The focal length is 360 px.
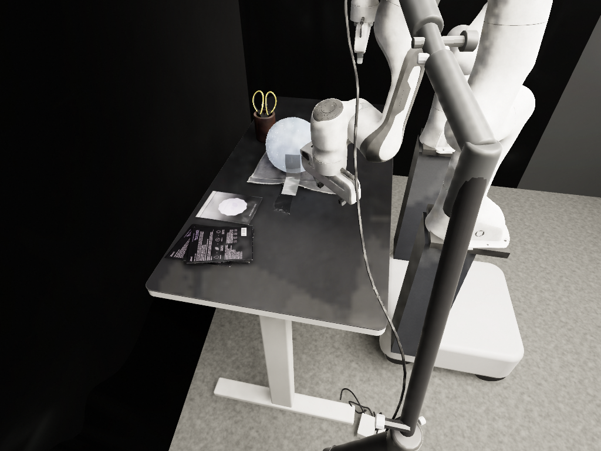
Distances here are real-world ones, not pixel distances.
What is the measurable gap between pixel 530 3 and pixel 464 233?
20.54 inches

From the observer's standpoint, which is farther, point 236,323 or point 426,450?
point 236,323

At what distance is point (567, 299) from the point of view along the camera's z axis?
1860 mm

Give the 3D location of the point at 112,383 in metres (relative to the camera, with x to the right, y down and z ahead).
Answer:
(-0.716, 0.600, 1.382)

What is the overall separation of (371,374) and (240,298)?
3.136 ft

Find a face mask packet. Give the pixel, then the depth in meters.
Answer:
[209,240], 1.005 meters

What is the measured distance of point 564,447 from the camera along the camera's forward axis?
1365 millimetres

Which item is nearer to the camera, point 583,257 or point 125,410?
point 125,410

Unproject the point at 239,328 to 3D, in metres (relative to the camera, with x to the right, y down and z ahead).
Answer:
(-0.293, 0.496, 1.749)

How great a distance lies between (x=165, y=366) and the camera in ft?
5.070

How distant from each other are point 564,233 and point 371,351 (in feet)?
4.931

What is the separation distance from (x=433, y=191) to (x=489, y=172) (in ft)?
3.868

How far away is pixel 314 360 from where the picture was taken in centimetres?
162.7

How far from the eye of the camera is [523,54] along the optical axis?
69.0 centimetres

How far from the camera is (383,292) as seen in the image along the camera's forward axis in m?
0.889

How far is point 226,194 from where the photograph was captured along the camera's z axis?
46.51 inches

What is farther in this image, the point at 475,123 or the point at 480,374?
the point at 480,374

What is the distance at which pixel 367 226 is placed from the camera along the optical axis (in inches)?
42.04
